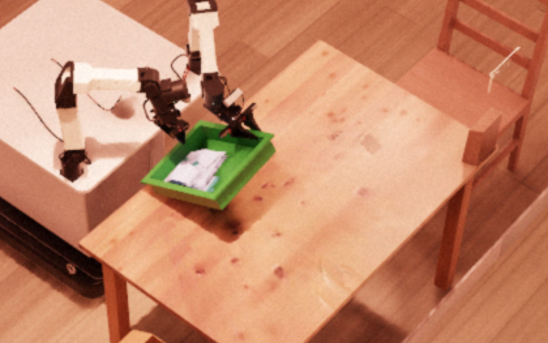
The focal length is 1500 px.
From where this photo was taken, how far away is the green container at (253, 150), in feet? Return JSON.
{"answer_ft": 14.8}

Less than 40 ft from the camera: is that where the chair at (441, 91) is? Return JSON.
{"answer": true}

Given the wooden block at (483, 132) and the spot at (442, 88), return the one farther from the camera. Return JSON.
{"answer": "spot at (442, 88)"}

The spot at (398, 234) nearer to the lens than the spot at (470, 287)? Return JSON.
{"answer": true}

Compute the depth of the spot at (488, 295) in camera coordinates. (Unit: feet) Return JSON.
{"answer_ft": 17.7}

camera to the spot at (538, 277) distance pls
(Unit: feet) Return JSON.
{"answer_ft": 17.9}

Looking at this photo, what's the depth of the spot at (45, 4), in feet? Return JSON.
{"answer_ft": 17.1}

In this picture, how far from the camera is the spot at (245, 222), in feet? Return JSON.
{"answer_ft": 15.2}

